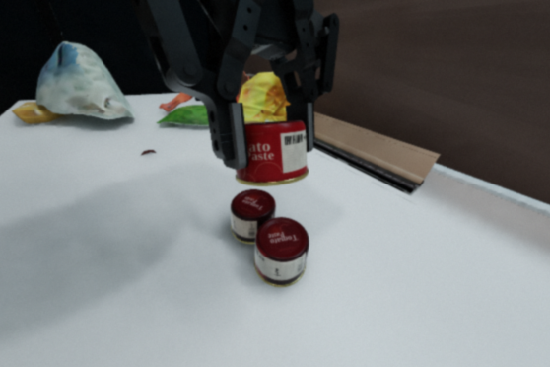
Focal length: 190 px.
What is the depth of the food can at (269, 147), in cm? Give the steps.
Real span ≈ 3.8 cm
Endpoints: (268, 122), (272, 186)
Apparent span = √((272 - 268)² + (186 - 122)²) = 64 px
Distance = focal length × real span / apparent span = 190 × 3.8 / 64 = 11.3 cm
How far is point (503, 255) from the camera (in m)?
0.227
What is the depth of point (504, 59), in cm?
29.3
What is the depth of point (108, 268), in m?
0.178
